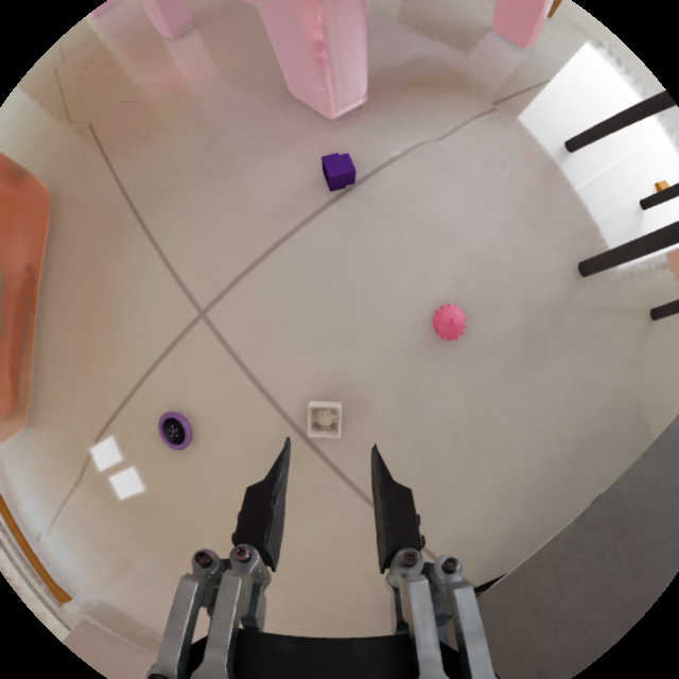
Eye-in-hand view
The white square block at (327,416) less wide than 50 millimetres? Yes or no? Yes
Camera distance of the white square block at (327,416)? 182 millimetres
